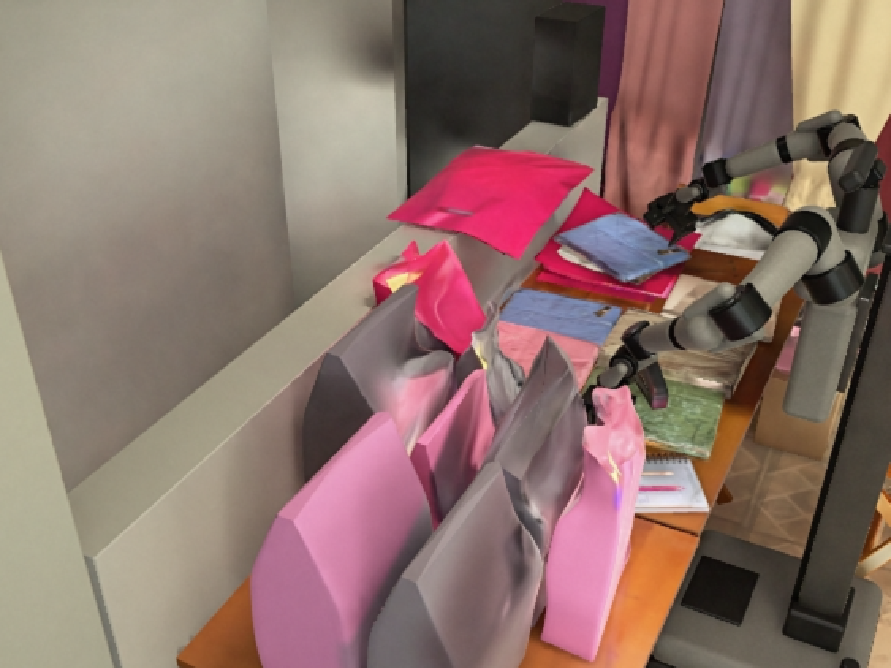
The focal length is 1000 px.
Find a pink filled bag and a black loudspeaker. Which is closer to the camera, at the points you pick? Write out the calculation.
Pink filled bag: at (586, 573), depth ≈ 158.7 cm
Black loudspeaker: at (576, 37), depth ≈ 266.9 cm
Compare the depths: 158.7 < 266.9
Closer: pink filled bag
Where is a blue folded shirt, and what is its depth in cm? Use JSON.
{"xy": [630, 260], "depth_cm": 272.3}
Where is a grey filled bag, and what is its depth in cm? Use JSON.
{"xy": [480, 546], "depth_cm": 143.0}
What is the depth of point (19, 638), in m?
1.360
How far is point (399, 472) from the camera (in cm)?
158.5
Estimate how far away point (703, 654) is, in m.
2.381
